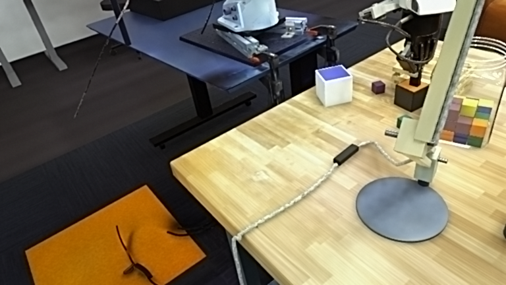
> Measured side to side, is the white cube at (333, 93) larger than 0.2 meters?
no
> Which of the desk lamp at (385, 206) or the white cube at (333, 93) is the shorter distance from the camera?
the desk lamp
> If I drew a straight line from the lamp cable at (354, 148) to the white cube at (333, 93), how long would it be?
0.202 meters
